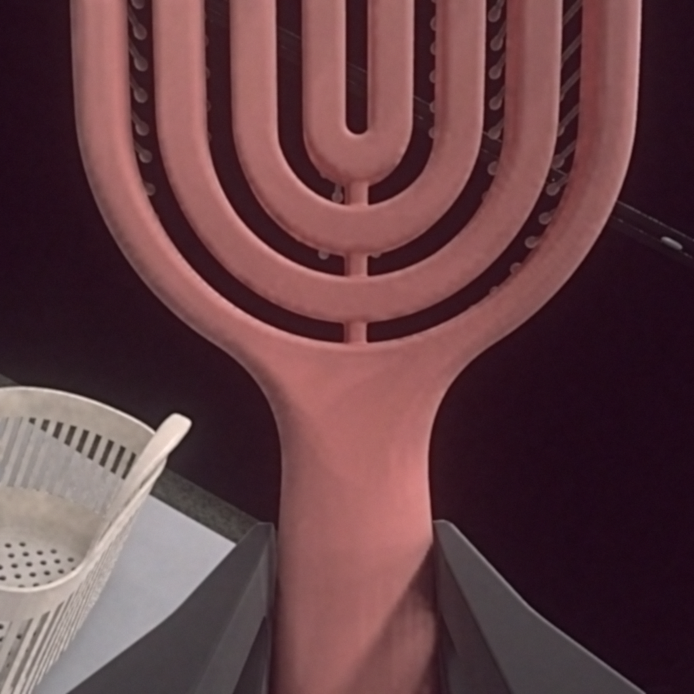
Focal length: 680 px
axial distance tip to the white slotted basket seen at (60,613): 13.8cm
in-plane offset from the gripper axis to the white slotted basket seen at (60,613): left by 13.1cm and down by 16.2cm
